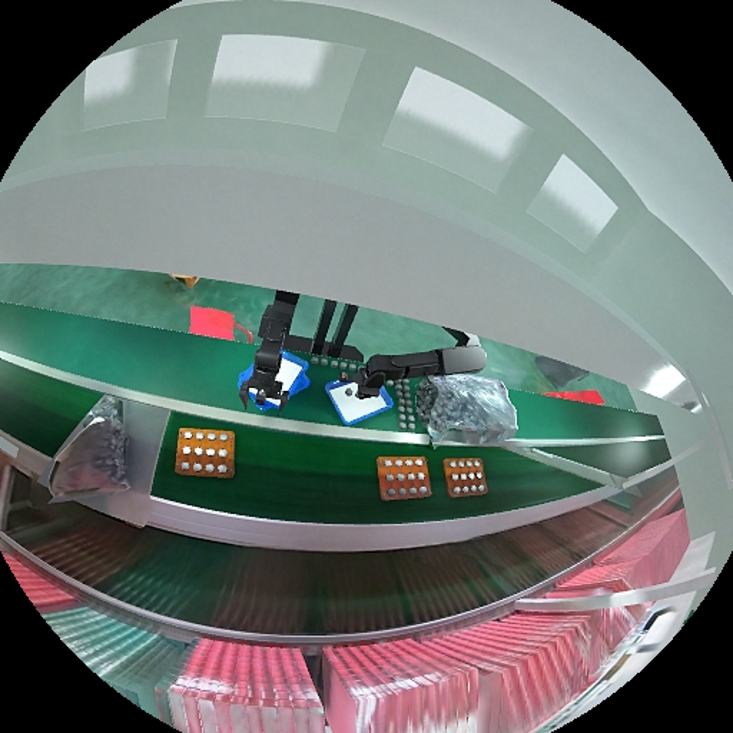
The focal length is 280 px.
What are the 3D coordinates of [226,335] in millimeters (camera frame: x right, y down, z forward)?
(-759, -167, 1403)

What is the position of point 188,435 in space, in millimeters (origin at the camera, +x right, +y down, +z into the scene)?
(-561, 218, 749)

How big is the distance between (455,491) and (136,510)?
1.07 m

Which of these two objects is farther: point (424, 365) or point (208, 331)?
point (208, 331)

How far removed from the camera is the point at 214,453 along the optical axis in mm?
754

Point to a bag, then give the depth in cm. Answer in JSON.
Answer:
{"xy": [93, 465], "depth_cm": 51.8}

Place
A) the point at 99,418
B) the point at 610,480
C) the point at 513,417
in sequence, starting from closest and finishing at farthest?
the point at 99,418 < the point at 513,417 < the point at 610,480

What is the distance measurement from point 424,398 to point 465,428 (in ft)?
0.68

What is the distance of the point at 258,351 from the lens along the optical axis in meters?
0.74

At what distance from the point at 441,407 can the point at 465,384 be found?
0.15m

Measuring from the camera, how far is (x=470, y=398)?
1.05 metres

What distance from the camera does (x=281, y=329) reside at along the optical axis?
33.22 inches

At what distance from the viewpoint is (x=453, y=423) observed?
1019mm

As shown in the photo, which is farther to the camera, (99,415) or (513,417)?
(513,417)

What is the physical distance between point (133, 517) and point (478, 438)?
126.0cm

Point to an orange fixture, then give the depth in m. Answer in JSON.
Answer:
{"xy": [382, 483], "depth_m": 0.883}

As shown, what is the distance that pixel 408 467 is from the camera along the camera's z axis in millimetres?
945

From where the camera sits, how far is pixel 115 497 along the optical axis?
543mm

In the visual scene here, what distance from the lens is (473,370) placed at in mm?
858
